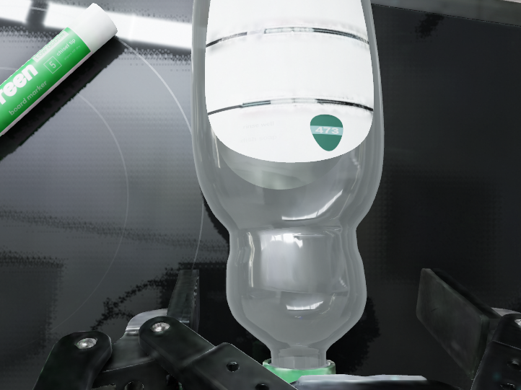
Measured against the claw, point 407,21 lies right.
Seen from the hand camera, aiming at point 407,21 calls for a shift up.
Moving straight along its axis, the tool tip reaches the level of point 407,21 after 9.4 cm.
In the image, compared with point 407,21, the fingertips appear lower.
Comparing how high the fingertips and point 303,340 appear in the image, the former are higher.
